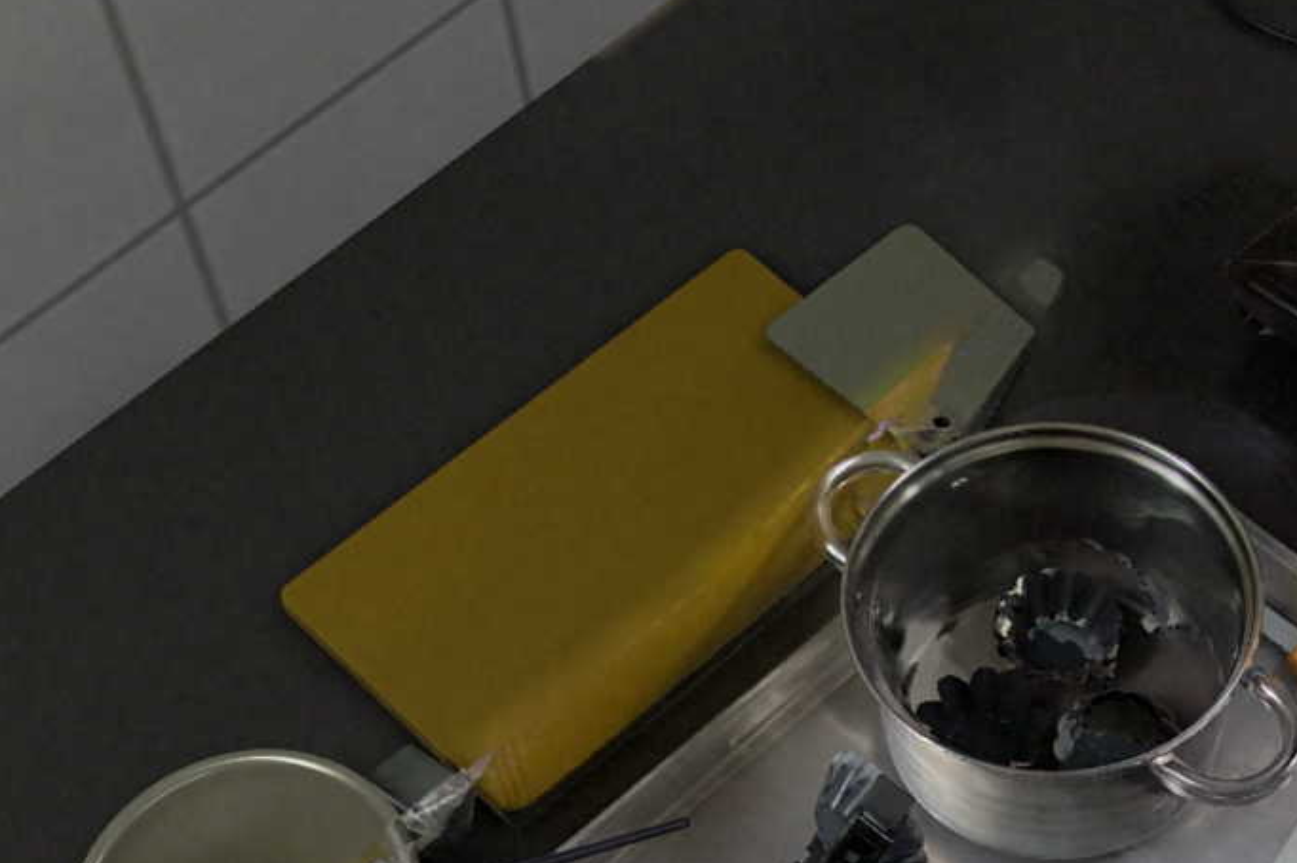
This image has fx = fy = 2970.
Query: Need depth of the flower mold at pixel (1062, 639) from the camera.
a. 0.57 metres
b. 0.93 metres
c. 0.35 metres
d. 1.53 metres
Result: d
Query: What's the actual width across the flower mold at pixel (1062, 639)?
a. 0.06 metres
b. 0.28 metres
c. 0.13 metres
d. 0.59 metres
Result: a
